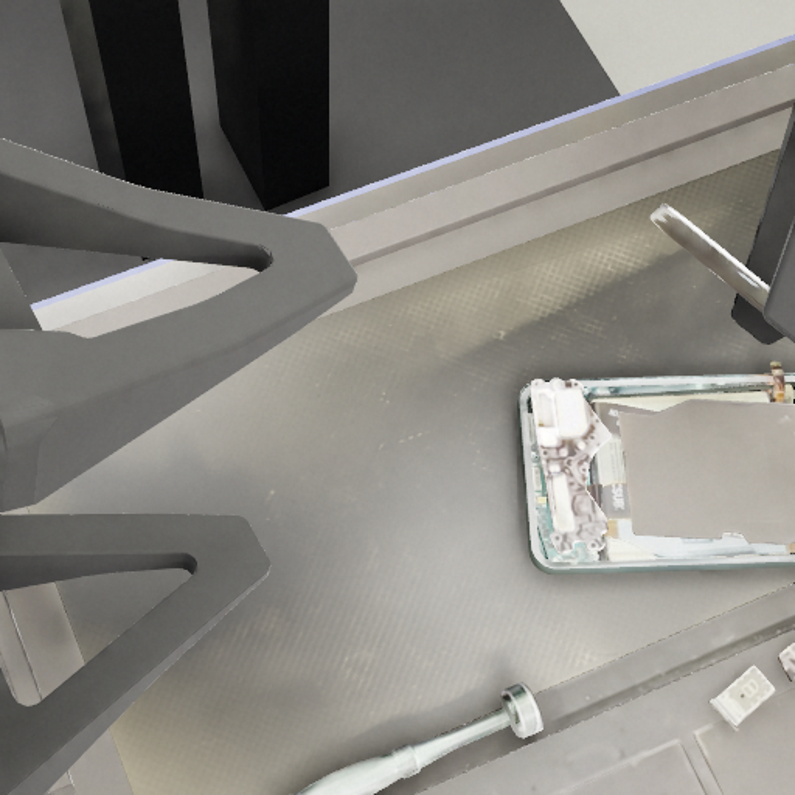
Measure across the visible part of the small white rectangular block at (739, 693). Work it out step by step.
Physical size ≈ 1.1 cm
Endpoints: (731, 683), (754, 710)
Size in the image = √((754 - 731)² + (710 - 683)²) = 35 px
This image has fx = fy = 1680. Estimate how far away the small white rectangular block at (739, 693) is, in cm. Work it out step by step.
Depth = focal length × physical size / size in the image = 1680 × 1.1 / 35 = 52.8 cm
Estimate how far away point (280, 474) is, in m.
0.573
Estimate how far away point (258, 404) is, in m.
0.583
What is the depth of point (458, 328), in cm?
59.8
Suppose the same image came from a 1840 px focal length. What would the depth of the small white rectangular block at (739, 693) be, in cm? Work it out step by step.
Depth = focal length × physical size / size in the image = 1840 × 1.1 / 35 = 57.8 cm
